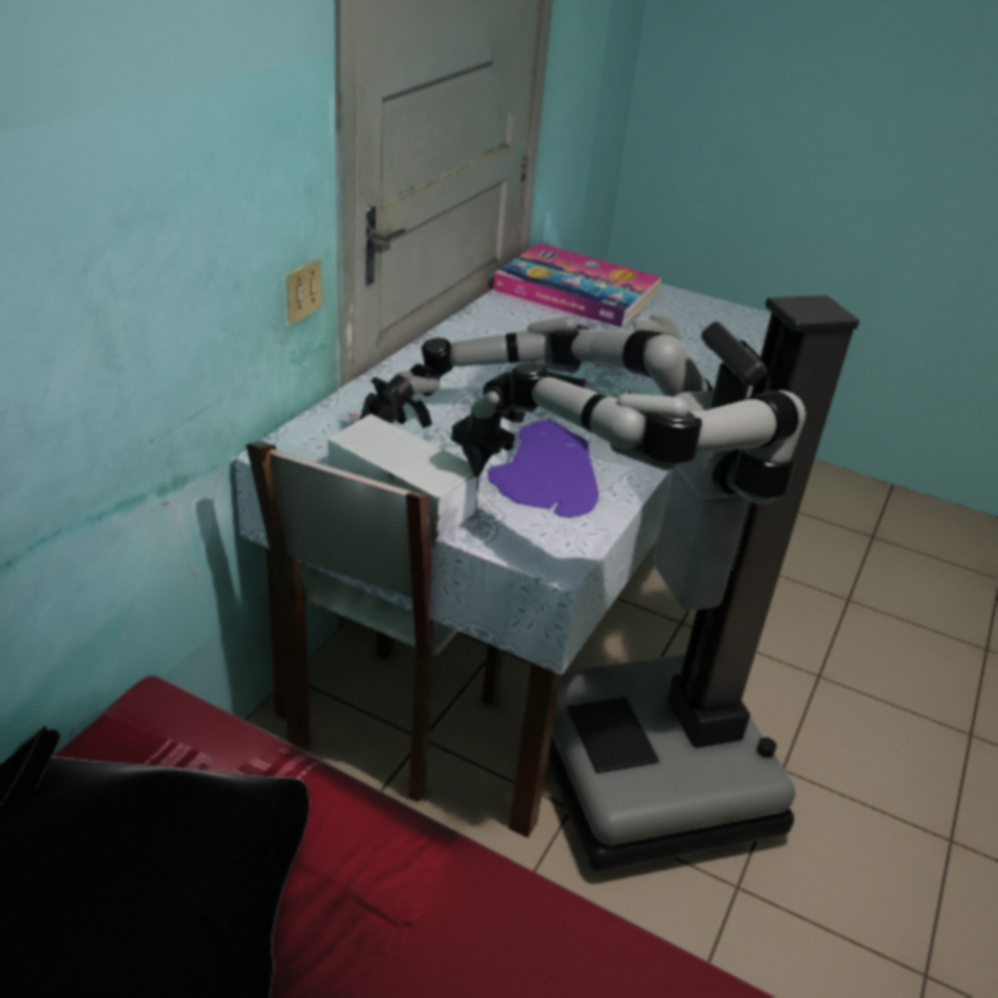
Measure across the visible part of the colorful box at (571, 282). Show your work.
Physical span ≈ 41.2 cm
Endpoints: (506, 264), (646, 303)
Span in pixels = √((646 − 506)² + (303 − 264)²) = 145 px
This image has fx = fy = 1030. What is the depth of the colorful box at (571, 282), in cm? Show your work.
Distance = focal length × physical span ÷ span in pixels = 1030 × 41.2 ÷ 145 = 292.7 cm
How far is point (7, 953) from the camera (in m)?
1.42
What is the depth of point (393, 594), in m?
2.06
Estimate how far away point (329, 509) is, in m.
1.95
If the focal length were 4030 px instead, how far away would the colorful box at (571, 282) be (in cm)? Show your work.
Distance = focal length × physical span ÷ span in pixels = 4030 × 41.2 ÷ 145 = 1145.1 cm
